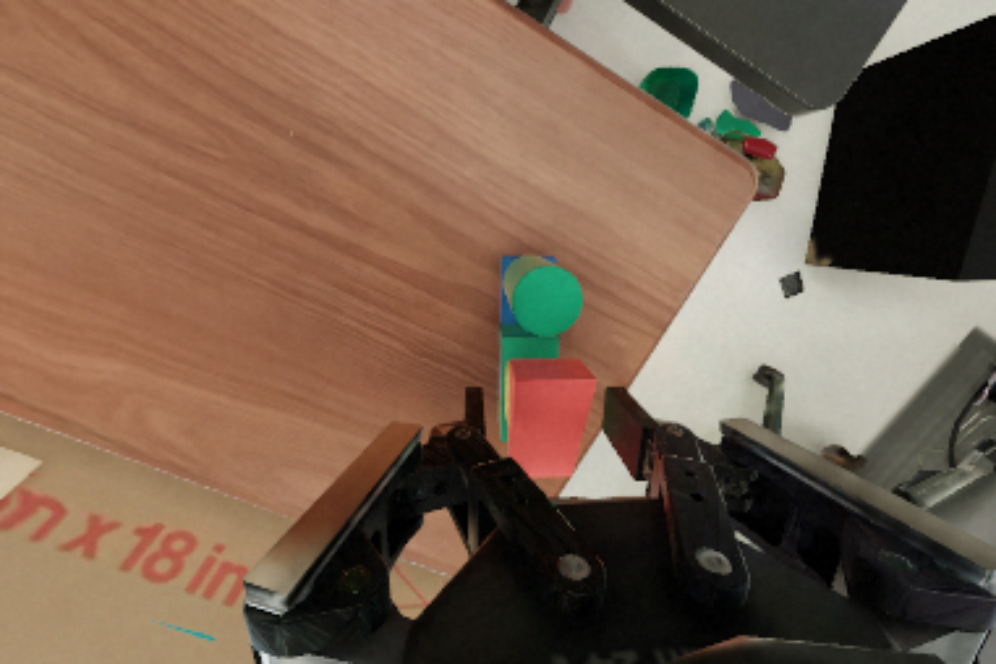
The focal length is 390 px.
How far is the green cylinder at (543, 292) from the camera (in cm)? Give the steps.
Physical size: about 2.8 cm
Edge pixels: (517, 318), (567, 269)
Apparent size = sqrt((567 - 517)^2 + (318 - 269)^2) = 70 px
Distance = focal length * physical size / apparent size = 390 * 2.8 / 70 = 15.6 cm
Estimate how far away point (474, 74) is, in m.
0.20
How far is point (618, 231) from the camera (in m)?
0.23
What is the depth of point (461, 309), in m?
0.24
